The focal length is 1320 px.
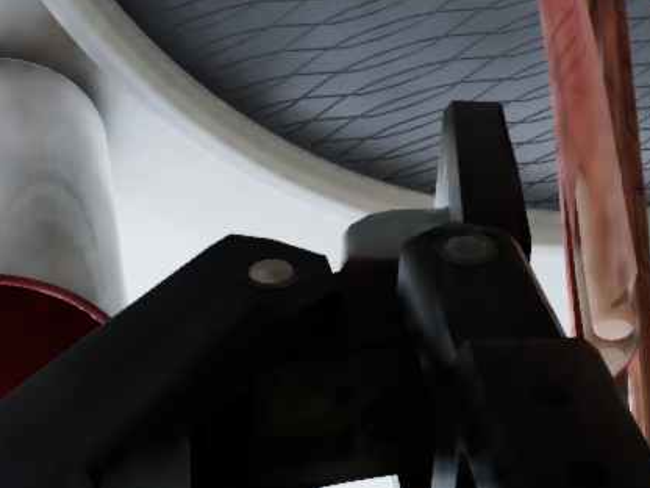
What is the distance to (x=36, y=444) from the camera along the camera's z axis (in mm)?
96

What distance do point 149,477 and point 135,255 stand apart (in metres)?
0.407

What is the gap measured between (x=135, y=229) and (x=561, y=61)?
0.326 meters

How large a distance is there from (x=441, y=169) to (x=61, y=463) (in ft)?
0.260

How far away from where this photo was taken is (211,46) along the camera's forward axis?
0.410m

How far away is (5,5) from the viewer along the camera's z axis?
41.9 centimetres

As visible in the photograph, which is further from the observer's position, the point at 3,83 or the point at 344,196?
the point at 344,196

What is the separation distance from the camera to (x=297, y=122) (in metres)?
0.436

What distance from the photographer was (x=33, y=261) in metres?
0.359

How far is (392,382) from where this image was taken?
4.79 inches

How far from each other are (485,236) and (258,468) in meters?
0.030

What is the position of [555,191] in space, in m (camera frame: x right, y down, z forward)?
(0.083, -0.019, 0.475)

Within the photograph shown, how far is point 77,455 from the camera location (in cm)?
9.5

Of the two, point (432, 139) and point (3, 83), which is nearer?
point (3, 83)

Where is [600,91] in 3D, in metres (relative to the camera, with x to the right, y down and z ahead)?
(0.036, -0.020, 0.170)

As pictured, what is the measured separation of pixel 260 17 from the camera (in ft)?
1.328
